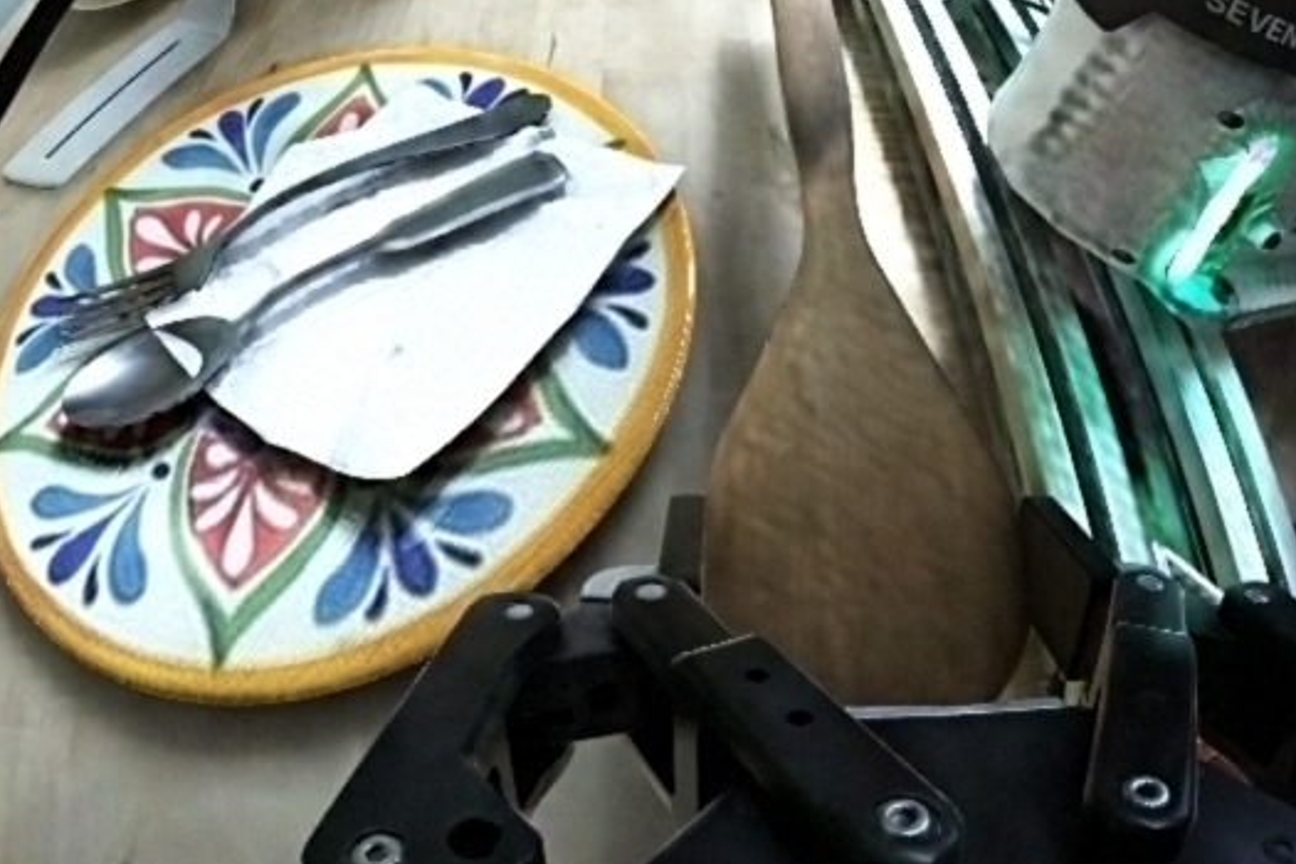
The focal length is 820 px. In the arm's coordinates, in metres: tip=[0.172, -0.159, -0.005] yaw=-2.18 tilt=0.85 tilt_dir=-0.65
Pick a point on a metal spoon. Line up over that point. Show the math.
Metal spoon: pixel (146, 373)
Going straight down, the gripper lands at: (814, 608)
Offset right in the picture ~ -0.218 m
Offset up in the picture ~ 0.063 m
Picture right, in the arm's axes = (cos(yaw), sin(yaw)) = (cos(-2.18), sin(-2.18)) = (-0.572, -0.820)
Picture up, in the arm's axes = (-sin(yaw), cos(yaw)) = (0.820, -0.572)
Move = offset right * picture right + offset up * picture up = -0.218 * (-0.572, -0.820) + 0.063 * (0.820, -0.572) = (0.176, 0.143) m
Target = tip + move = (0.172, -0.159) + (0.176, 0.143) = (0.348, -0.016) m
Length of the move = sqrt(0.176**2 + 0.143**2) = 0.227 m
Lined up before moving (within 0.02 m)? 0.227 >= 0.02, so no
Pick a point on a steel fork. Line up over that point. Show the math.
Steel fork: pixel (490, 127)
Going straight down, the gripper lands at: (814, 608)
Offset right in the picture ~ -0.112 m
Offset up in the picture ~ 0.169 m
Picture right, in the arm's axes = (cos(yaw), sin(yaw)) = (cos(-2.18), sin(-2.18)) = (-0.572, -0.820)
Picture up, in the arm's axes = (-sin(yaw), cos(yaw)) = (0.820, -0.572)
Move = offset right * picture right + offset up * picture up = -0.112 * (-0.572, -0.820) + 0.169 * (0.820, -0.572) = (0.203, -0.005) m
Target = tip + move = (0.172, -0.159) + (0.203, -0.005) = (0.375, -0.164) m
Length of the move = sqrt(0.203**2 + (-0.005)**2) = 0.203 m
Lined up before moving (within 0.02 m)? 0.203 >= 0.02, so no
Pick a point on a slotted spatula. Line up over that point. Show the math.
Slotted spatula: pixel (109, 99)
Going straight down, the gripper lands at: (814, 608)
Offset right in the picture ~ -0.340 m
Offset up in the picture ~ 0.238 m
Picture right, in the arm's axes = (cos(yaw), sin(yaw)) = (cos(-2.18), sin(-2.18)) = (-0.572, -0.820)
Picture up, in the arm's axes = (-sin(yaw), cos(yaw)) = (0.820, -0.572)
Move = offset right * picture right + offset up * picture up = -0.340 * (-0.572, -0.820) + 0.238 * (0.820, -0.572) = (0.390, 0.143) m
Target = tip + move = (0.172, -0.159) + (0.390, 0.143) = (0.562, -0.016) m
Length of the move = sqrt(0.390**2 + 0.143**2) = 0.415 m
Lined up before moving (within 0.02 m)? 0.415 >= 0.02, so no
